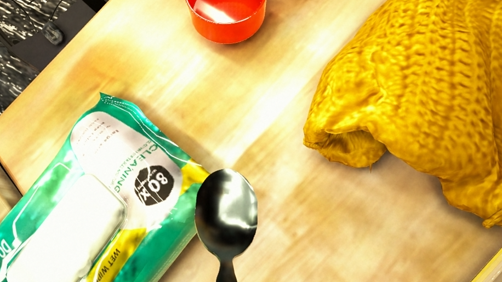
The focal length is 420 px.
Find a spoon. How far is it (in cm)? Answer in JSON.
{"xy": [217, 229], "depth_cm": 20.9}
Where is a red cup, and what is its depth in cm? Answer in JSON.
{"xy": [218, 12], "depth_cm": 39.7}
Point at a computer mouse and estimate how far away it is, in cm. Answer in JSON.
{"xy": [54, 33], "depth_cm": 143.7}
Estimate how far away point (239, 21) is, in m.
0.35
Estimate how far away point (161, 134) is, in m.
0.36
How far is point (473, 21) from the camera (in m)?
0.28
